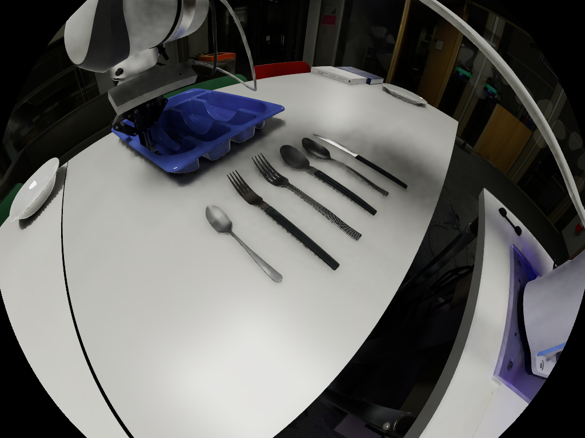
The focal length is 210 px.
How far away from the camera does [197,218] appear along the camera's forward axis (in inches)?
9.91

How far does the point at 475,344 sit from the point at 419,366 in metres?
0.525

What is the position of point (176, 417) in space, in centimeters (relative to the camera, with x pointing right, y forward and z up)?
(-10.8, 10.6, -18.5)

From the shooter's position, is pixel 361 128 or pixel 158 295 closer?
pixel 158 295

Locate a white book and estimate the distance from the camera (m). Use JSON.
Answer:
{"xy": [331, 73], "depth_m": 0.791}

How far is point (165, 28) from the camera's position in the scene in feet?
0.394

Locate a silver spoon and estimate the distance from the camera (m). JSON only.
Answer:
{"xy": [215, 220], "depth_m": 0.247}

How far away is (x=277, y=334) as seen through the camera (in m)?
0.176

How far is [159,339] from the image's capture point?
0.506 feet

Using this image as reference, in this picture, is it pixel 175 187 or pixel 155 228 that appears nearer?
pixel 155 228

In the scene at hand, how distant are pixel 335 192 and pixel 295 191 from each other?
63mm

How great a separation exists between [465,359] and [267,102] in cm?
55.3

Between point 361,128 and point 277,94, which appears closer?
point 361,128

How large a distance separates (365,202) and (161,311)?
0.971ft

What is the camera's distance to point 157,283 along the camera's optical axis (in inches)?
7.52

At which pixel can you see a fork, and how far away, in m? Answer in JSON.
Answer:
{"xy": [253, 201], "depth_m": 0.274}

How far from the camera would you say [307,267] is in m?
0.225

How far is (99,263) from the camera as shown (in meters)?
0.188

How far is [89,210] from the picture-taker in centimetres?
23.8

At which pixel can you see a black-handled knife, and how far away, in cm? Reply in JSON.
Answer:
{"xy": [359, 158], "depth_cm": 36.5}

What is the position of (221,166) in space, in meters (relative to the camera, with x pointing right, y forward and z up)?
(-0.118, 0.321, 0.087)
